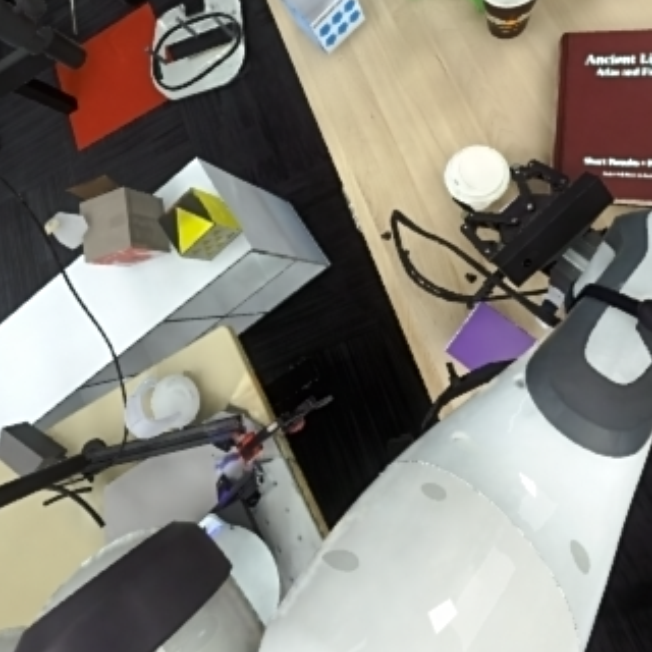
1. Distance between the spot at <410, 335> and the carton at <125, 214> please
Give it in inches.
~28.4in
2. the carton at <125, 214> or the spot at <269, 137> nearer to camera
Closer: the carton at <125, 214>
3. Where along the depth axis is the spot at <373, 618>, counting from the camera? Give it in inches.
Roughly 7.7in.
